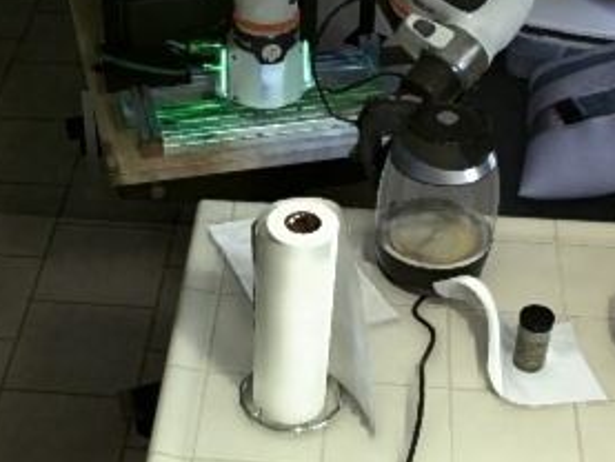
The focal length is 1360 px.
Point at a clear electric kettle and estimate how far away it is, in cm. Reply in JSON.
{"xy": [420, 236], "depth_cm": 176.1}
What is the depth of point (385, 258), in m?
1.833
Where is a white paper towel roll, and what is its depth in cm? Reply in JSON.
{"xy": [314, 334], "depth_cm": 157.4}
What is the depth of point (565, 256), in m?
1.897
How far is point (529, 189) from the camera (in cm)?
276.3
